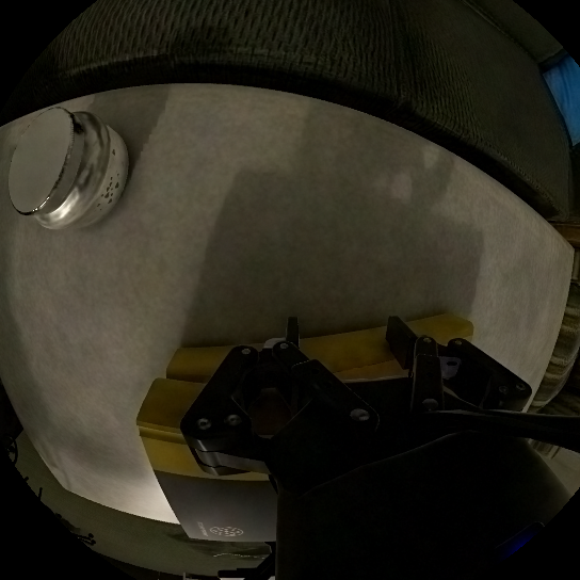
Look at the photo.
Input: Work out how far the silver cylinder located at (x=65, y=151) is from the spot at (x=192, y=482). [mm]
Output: Approximately 184 millimetres
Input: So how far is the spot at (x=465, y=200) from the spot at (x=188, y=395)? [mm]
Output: Approximately 280 millimetres
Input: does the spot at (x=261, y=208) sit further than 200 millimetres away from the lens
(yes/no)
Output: No
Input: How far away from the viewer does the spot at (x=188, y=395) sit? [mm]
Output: Approximately 109 millimetres
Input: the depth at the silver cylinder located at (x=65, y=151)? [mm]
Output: Approximately 67 millimetres
